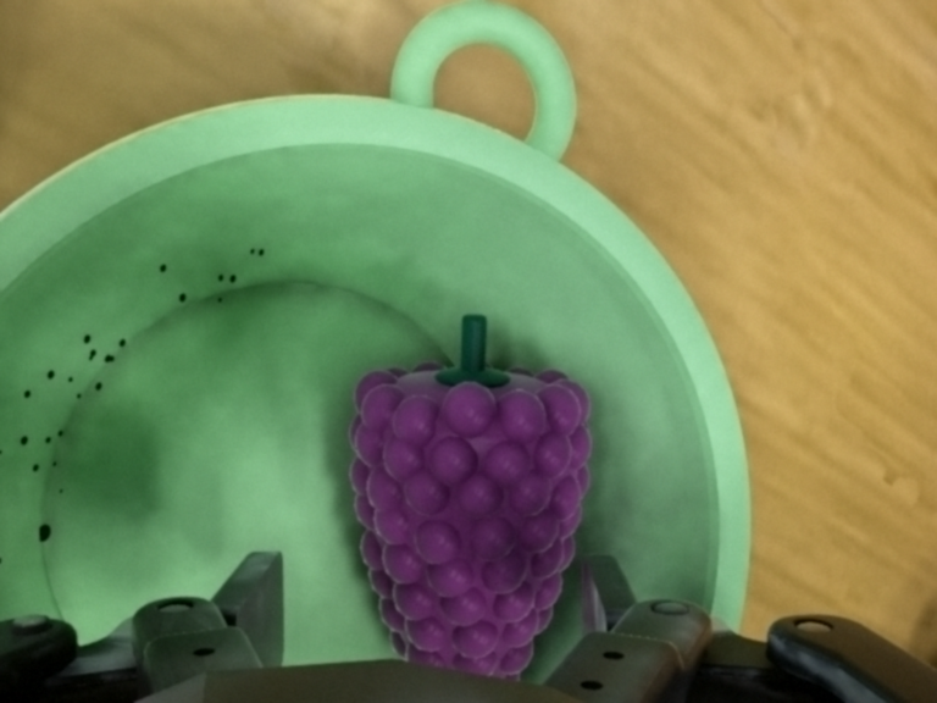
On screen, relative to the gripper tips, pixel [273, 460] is higher.
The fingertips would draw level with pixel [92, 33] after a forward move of 11 mm.
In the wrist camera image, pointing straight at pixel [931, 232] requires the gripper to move up.
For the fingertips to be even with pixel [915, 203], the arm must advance 96 mm.
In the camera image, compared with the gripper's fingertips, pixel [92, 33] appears higher.
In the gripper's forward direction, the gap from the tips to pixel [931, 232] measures 98 mm.
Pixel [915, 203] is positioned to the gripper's right.
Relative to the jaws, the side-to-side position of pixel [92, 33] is 66 mm left.
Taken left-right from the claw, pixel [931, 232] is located 137 mm right.
